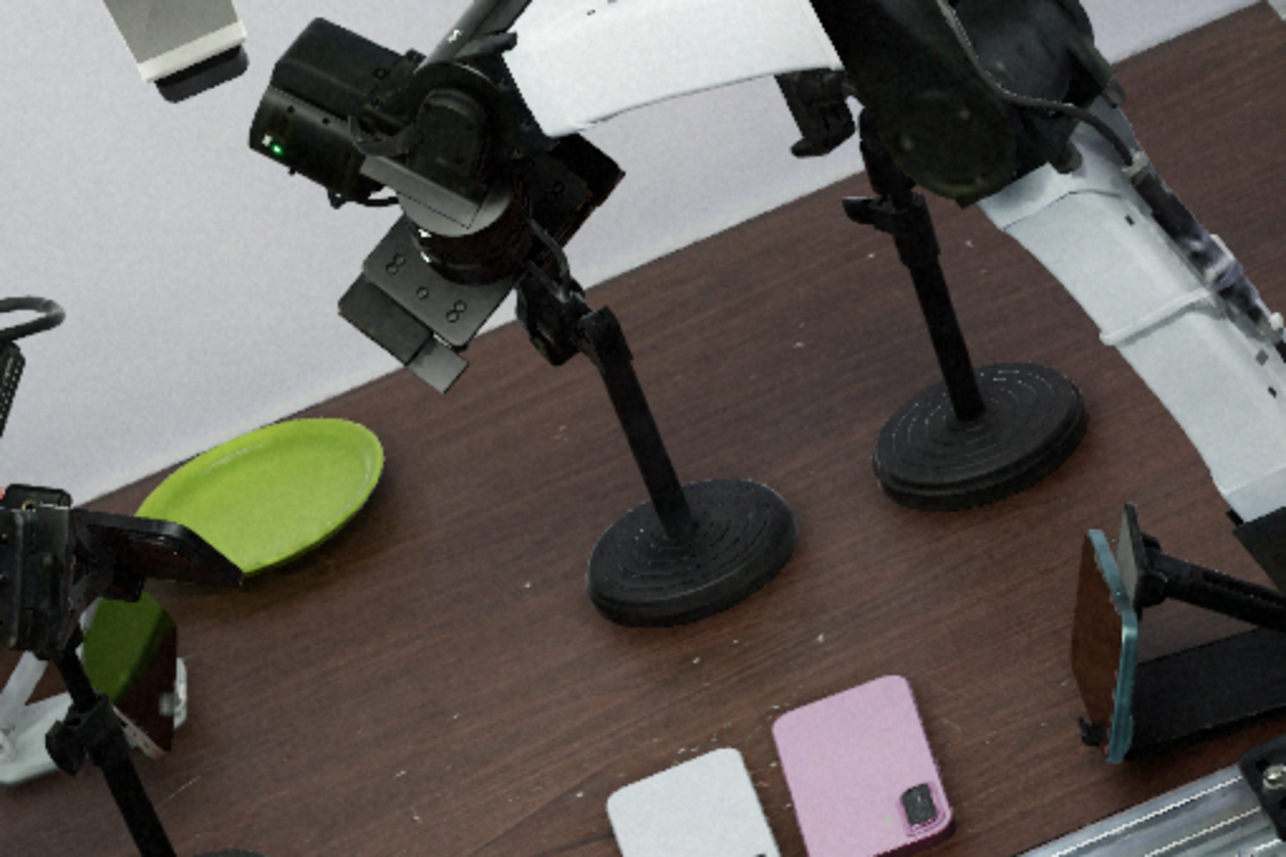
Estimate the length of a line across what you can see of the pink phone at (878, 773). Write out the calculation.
Actual size ≈ 7.1 cm
Opposite edges: (792, 802), (932, 755)
Size in the image = √((932 - 792)² + (802 - 755)²) = 148 px
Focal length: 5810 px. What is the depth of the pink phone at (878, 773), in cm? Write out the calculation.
Depth = focal length · actual size / size in the image = 5810 · 7.1 / 148 = 278.7 cm
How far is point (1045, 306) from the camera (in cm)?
310.3
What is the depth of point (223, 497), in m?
3.25
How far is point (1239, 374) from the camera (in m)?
2.55
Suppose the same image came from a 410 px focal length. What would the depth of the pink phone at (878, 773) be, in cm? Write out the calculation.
Depth = focal length · actual size / size in the image = 410 · 7.1 / 148 = 19.7 cm
